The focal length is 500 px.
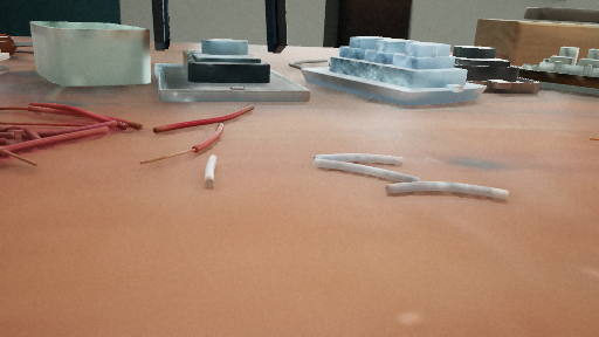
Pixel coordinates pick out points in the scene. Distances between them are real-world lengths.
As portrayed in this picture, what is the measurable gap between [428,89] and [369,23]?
2.116ft

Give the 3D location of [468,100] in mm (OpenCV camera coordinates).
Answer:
(106, -43, 317)

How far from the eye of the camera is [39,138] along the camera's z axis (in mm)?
178

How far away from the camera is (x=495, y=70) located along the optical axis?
37.0 cm

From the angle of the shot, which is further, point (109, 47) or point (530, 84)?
point (530, 84)

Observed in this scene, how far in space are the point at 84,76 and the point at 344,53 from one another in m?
0.169

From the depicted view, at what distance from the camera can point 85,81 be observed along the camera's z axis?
0.298m

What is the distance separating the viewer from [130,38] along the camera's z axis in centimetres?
30.5

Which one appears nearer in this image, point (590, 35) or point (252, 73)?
point (252, 73)

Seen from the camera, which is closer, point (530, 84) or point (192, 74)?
point (192, 74)

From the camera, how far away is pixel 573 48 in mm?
395

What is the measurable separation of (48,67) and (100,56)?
3.5 centimetres

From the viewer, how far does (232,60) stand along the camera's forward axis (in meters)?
0.298

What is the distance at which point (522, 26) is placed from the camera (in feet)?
1.868

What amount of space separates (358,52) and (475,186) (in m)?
0.209

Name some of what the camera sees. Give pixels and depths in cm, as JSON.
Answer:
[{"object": "white electrical fitting", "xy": [417, 69], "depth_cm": 29.9}, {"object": "pale green socket box", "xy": [102, 59], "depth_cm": 29.9}]

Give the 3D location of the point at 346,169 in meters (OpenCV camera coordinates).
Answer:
(0.016, 0.000, 0.166)

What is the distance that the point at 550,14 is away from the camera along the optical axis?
0.592m
